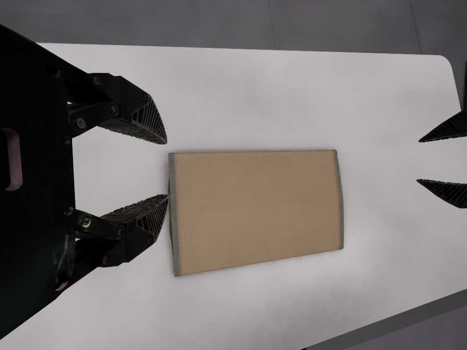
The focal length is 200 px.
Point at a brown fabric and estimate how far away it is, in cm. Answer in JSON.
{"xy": [217, 199], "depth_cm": 34.8}
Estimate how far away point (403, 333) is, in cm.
133.8
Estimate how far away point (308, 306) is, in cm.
39.2
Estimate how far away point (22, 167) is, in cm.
5.6
